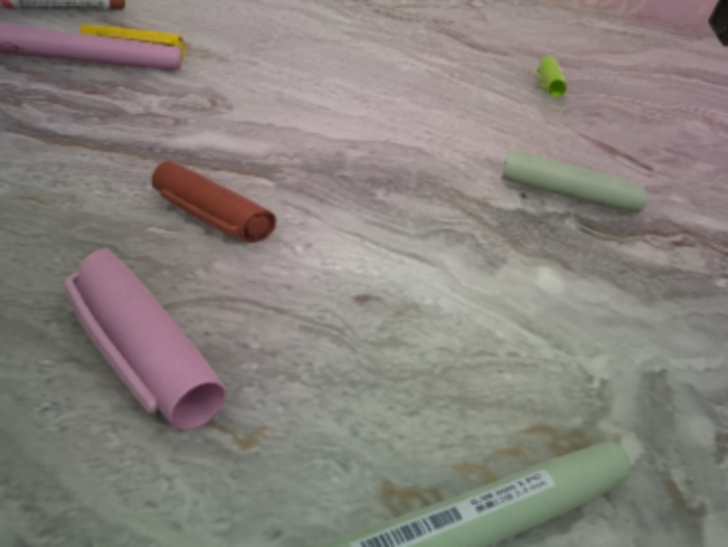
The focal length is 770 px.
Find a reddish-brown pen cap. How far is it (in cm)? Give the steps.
Position in the image: (170, 183)
Edge pixels: (154, 173), (271, 234)
Size in the image = sqrt((271 - 154)**2 + (234 - 173)**2) = 132 px
Actual size ~ 4.2 cm
Distance from the camera = focal length * actual size / size in the image = 770 * 4.2 / 132 = 24.5 cm
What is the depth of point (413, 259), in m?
0.250
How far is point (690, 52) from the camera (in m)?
0.611
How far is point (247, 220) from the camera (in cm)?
22.9
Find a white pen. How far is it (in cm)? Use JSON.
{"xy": [112, 0], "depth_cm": 38.0}
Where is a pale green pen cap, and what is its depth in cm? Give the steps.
Position in the image: (582, 178)
Edge pixels: (504, 163), (646, 200)
Size in the image = sqrt((646 - 504)**2 + (200 - 163)**2) = 147 px
Actual size ~ 5.9 cm
Distance from the camera = focal length * actual size / size in the image = 770 * 5.9 / 147 = 30.9 cm
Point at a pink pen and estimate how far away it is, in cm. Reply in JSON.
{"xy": [97, 47], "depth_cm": 31.9}
